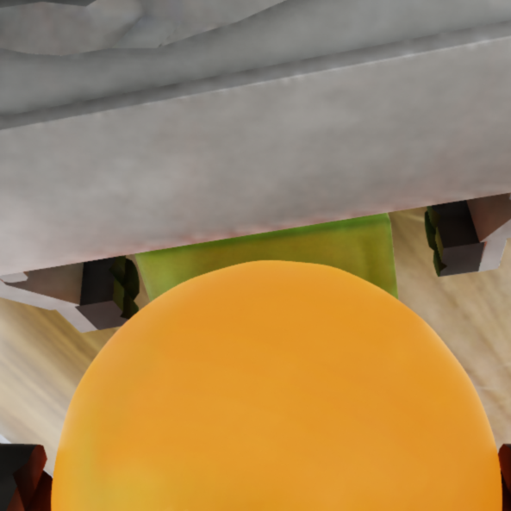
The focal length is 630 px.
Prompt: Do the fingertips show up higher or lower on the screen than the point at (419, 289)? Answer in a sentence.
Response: In the photo, the fingertips appear lower than the point at (419, 289).

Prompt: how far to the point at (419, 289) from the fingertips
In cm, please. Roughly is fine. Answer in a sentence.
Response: From the end effector fingertips to the point at (419, 289) it is 11 cm.

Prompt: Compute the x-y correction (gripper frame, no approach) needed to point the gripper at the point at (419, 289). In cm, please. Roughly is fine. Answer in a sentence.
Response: It's 5 cm right and 3 cm down in the gripper's frame.

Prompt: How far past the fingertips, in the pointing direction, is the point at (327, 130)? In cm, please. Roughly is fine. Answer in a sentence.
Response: Depth-wise, along the approach, the point at (327, 130) lies in front of the fingers by 1 cm.

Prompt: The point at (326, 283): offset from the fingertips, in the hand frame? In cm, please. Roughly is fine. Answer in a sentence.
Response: The end effector reaches the point at (326, 283) with its fingertips after moving 1 cm right, 3 cm up and 1 cm forward.

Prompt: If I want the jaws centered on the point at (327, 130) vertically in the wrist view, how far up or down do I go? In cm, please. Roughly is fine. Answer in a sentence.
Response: Looking through the wrist camera, the vertical separation between the gripper's forward line and the point at (327, 130) is 6 cm up.

